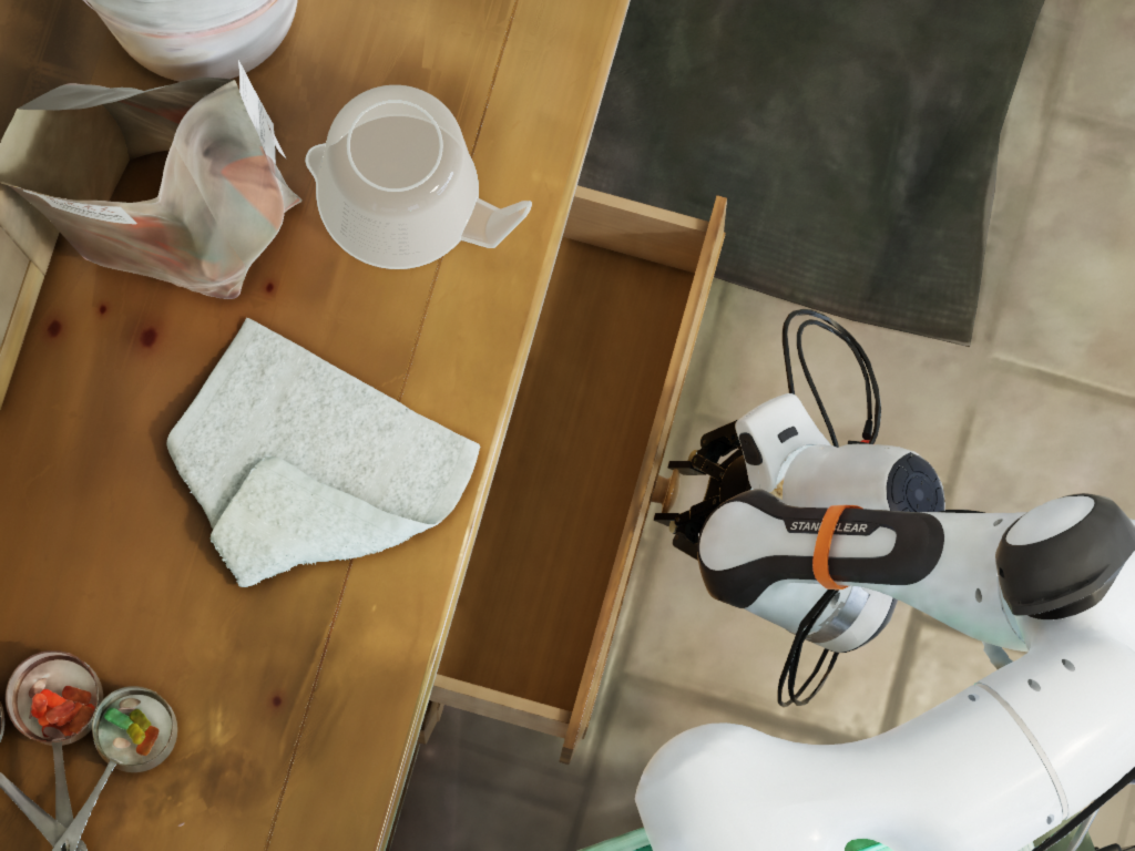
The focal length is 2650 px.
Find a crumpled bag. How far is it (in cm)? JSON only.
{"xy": [202, 236], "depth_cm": 197.7}
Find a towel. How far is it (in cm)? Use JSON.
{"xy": [330, 448], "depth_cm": 209.9}
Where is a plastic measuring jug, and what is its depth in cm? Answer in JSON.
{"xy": [392, 194], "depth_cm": 202.0}
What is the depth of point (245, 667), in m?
2.067
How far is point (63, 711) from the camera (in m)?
2.033
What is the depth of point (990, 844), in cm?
175.9
